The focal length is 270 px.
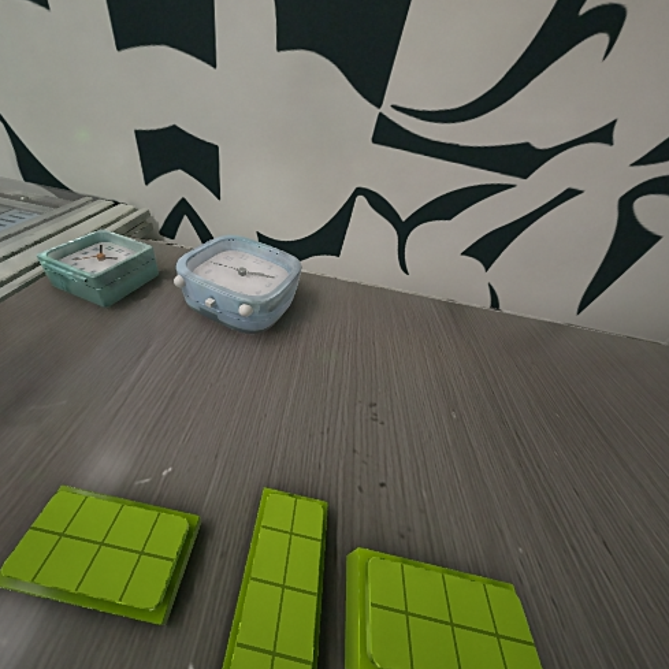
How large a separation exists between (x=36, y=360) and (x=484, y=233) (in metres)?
0.434

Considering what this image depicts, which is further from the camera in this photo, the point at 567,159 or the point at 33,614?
the point at 567,159

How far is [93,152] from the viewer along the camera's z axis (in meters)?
0.262

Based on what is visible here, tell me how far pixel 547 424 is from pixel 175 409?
0.843ft

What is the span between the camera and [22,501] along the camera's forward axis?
112 mm

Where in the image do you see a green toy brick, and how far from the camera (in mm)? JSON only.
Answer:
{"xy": [446, 645], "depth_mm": 111}

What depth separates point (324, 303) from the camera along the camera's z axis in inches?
10.41

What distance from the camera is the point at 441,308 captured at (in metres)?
0.305

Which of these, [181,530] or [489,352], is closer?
[181,530]

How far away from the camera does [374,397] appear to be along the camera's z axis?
0.667 feet

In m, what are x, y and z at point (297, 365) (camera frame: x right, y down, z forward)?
(-0.033, 0.019, 0.204)

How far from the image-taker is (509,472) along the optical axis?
19.3 cm

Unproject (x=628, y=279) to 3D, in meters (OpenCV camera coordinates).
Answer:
(0.342, -0.076, 0.376)

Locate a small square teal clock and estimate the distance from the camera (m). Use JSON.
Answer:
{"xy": [126, 261], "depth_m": 0.192}

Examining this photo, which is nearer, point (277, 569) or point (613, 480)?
point (277, 569)

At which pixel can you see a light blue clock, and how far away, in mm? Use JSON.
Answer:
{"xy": [238, 278], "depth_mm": 199}

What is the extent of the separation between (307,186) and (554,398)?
0.307 meters

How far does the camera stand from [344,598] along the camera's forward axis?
0.129 metres

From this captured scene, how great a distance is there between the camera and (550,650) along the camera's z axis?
0.463 ft

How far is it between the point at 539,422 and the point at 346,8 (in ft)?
1.177
